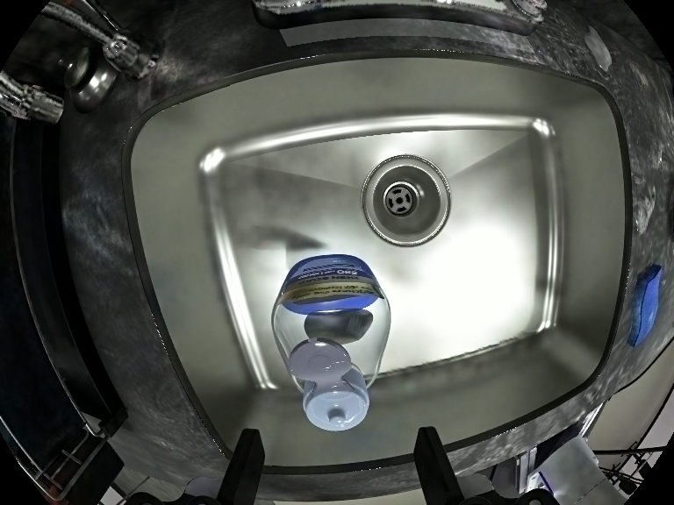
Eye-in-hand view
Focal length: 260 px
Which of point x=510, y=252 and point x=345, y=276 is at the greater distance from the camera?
Point x=510, y=252 is further.

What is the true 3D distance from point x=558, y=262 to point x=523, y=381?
It's about 19.6 cm.

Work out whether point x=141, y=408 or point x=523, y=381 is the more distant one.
I think point x=523, y=381.

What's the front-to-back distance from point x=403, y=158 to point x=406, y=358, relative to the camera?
4.7 cm more distance.

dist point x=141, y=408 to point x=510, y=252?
Around 53.1 cm.

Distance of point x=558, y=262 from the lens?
Close to 32.0 cm.

